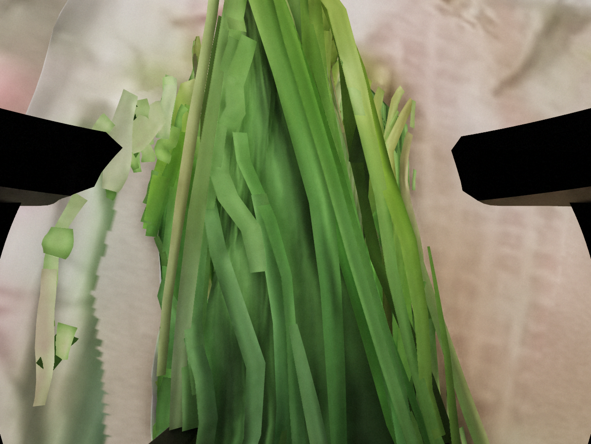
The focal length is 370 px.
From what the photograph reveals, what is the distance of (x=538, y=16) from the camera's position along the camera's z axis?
0.723 feet

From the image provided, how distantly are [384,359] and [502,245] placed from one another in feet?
0.50

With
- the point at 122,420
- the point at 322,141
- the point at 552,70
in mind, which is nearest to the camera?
the point at 322,141

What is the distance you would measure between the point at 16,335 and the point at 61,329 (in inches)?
4.20

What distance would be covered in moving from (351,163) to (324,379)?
0.191 feet

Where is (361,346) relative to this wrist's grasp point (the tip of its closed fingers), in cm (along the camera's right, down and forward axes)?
(1.8, -2.8, -2.1)

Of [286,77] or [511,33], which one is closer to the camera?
[286,77]

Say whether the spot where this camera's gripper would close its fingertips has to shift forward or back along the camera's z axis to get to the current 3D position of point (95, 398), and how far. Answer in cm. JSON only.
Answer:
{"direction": "forward", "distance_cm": 6.5}

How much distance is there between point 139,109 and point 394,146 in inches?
4.94

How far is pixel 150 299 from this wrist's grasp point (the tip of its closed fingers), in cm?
10.4

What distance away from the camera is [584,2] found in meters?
0.22

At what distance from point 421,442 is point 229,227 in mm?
66

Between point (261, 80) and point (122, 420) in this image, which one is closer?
point (261, 80)

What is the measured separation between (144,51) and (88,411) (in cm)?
19.3

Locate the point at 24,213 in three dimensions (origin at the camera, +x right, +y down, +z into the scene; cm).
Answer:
(-14.1, -0.4, 19.1)

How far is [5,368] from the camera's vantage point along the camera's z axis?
0.18 m

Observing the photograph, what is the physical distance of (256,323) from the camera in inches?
3.68

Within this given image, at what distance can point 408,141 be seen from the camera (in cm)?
19.6

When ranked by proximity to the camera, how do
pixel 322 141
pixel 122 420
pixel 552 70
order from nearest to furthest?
1. pixel 322 141
2. pixel 122 420
3. pixel 552 70

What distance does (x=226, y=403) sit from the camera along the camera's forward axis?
94 mm

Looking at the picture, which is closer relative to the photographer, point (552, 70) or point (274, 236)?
point (274, 236)

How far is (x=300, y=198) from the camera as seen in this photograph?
9.4 centimetres

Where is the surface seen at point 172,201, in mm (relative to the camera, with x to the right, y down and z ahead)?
(-58, -10, 171)

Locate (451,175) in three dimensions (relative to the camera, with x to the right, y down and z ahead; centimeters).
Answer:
(8.7, -2.6, 20.3)

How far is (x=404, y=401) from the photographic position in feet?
0.25

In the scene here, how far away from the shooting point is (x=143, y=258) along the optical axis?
0.614ft

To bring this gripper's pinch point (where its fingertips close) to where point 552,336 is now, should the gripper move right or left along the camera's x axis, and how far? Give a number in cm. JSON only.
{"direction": "right", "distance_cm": 13.2}
